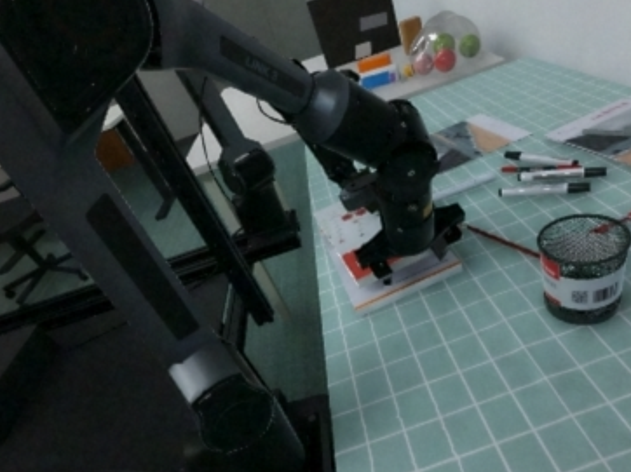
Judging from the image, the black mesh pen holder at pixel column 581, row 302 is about 12.8 centimetres long.
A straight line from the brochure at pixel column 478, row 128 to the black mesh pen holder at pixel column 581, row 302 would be 64.9 centimetres long.
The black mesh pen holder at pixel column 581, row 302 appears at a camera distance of 46.9 centimetres.
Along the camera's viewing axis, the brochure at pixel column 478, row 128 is 99.6 centimetres out.
